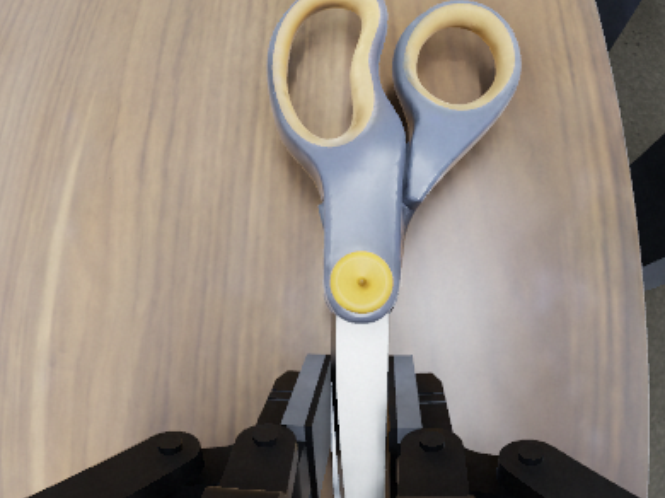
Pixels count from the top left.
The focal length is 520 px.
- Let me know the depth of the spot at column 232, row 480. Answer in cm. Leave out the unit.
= 8.5
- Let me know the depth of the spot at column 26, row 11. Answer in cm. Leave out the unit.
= 21.5
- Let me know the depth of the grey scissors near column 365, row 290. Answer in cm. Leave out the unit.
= 13.1
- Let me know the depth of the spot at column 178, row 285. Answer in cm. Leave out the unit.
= 17.4
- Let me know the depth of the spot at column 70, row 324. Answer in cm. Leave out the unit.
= 17.5
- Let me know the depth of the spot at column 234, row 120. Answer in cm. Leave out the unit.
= 18.6
